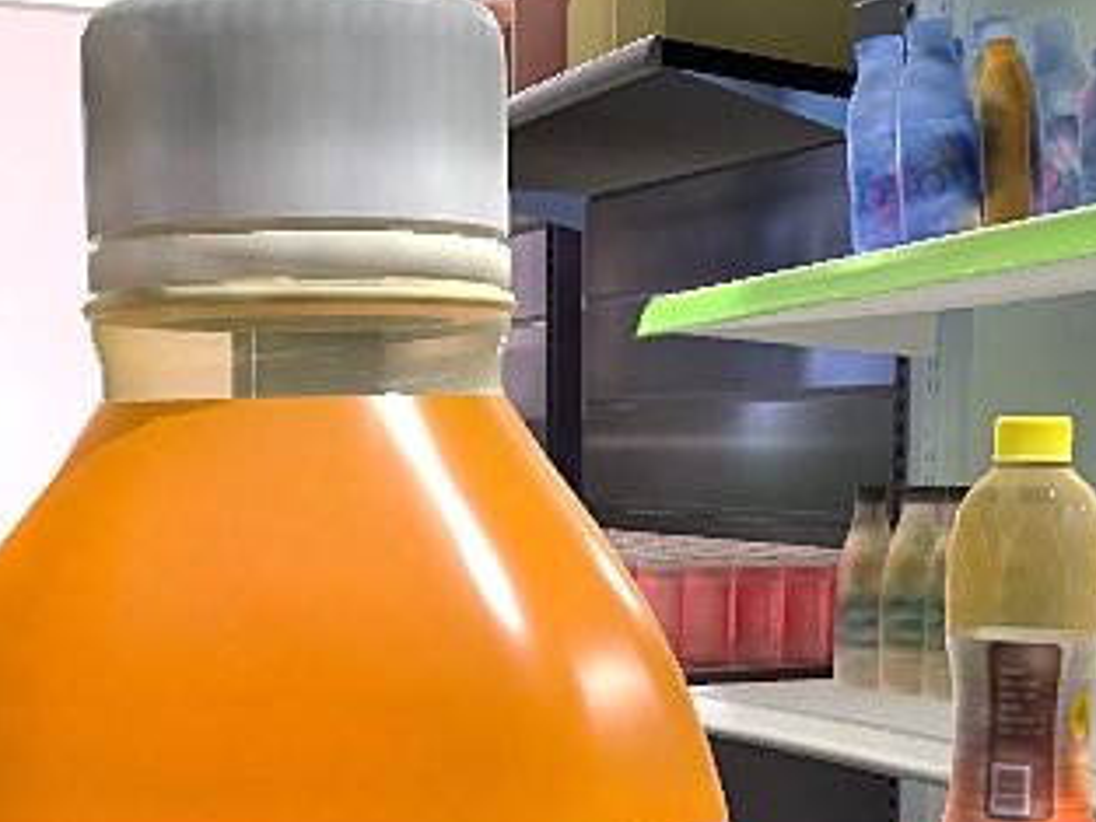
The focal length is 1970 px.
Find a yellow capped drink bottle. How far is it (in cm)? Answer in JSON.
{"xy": [1020, 711], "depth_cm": 82.5}
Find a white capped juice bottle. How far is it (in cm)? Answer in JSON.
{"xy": [334, 645], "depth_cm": 13.0}
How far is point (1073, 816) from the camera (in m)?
0.83
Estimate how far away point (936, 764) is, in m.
1.60
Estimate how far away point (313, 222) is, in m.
0.14
